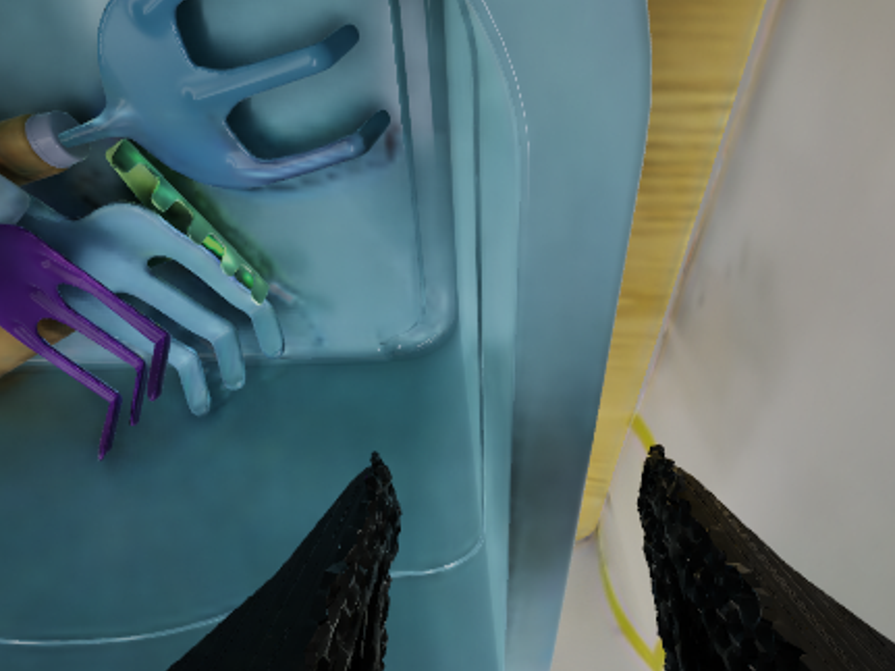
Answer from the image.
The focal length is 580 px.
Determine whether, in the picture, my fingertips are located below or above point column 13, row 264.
Below
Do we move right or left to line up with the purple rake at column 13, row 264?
Left
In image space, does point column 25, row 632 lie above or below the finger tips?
Below
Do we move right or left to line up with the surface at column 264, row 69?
Left
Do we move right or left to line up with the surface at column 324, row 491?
Left
